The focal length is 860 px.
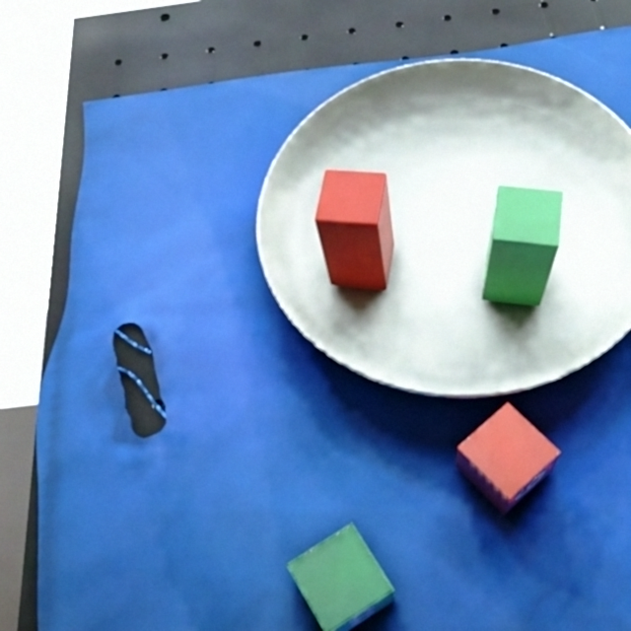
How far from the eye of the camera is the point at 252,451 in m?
0.40

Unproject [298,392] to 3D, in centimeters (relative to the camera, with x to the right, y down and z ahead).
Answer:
(-0.8, 3.7, 41.3)

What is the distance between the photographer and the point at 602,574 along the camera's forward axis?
0.36 metres

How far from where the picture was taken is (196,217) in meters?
0.47

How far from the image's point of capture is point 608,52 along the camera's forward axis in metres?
0.49

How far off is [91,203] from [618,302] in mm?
285

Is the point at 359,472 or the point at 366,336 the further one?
the point at 366,336

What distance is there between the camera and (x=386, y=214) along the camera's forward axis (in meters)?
0.41

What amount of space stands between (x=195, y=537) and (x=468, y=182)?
228mm

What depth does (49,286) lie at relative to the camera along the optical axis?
46.1 cm

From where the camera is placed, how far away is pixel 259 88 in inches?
20.04

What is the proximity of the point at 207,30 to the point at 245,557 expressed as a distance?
1.083ft

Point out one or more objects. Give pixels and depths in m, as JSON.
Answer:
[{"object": "red cube", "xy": [500, 477], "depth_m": 0.356}, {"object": "green cube", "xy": [332, 587], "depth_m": 0.343}, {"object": "green block", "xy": [515, 280], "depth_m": 0.399}, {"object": "red block", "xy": [370, 251], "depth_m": 0.400}]

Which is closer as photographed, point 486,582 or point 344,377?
point 486,582

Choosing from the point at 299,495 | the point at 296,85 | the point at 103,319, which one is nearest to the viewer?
the point at 299,495

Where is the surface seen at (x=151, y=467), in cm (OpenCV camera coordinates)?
(-7.7, 7.1, 40.3)

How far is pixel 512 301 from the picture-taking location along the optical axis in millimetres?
418

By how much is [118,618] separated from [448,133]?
0.975ft
